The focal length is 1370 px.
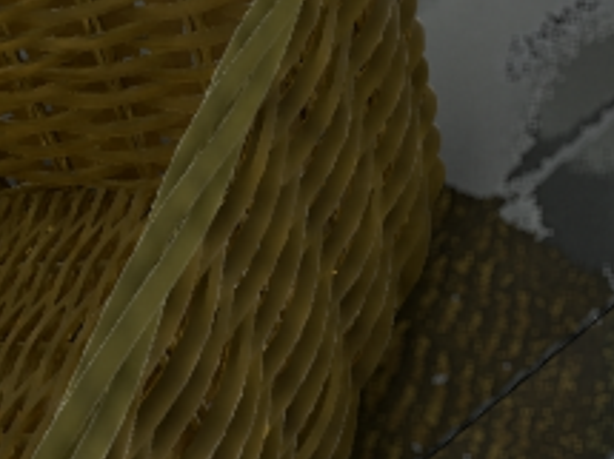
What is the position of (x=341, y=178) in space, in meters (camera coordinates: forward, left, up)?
(0.209, -0.005, 0.008)

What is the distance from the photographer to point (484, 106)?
268 millimetres

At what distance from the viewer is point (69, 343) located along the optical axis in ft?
0.89

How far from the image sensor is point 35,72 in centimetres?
30.0

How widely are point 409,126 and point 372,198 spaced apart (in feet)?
0.07

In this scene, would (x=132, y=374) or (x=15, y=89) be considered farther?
(x=15, y=89)

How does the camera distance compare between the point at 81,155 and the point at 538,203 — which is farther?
the point at 81,155

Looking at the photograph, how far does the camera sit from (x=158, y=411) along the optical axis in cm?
16.4

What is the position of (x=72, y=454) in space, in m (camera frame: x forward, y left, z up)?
(0.148, 0.024, -0.024)

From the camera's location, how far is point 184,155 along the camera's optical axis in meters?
0.17

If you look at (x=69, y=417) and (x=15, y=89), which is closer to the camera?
(x=69, y=417)

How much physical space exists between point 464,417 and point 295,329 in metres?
0.04

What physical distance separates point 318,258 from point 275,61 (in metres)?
0.04

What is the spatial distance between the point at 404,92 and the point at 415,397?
0.171 feet

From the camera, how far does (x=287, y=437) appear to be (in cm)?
20.0

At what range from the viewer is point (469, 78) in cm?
27.7

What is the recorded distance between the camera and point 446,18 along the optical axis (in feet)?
0.97

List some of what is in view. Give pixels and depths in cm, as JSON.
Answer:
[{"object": "brown wicker basket", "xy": [278, 297], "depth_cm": 19.2}]
